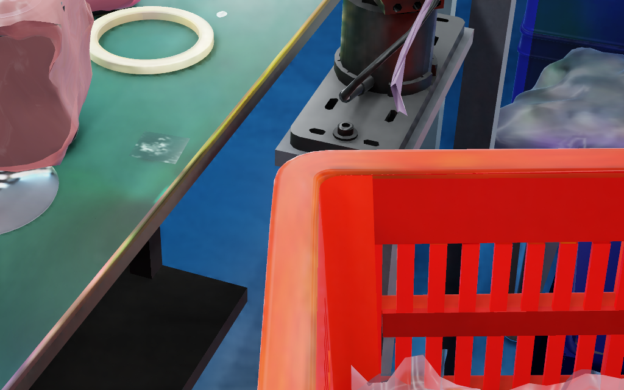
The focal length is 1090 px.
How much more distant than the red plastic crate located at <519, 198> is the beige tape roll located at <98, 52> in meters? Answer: 0.251
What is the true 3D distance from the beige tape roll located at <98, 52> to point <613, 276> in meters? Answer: 0.572
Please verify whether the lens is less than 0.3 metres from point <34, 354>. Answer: No.
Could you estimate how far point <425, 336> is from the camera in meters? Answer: 0.596
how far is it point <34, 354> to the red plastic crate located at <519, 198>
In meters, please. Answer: 0.257
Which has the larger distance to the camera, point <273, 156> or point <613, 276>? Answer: point <273, 156>
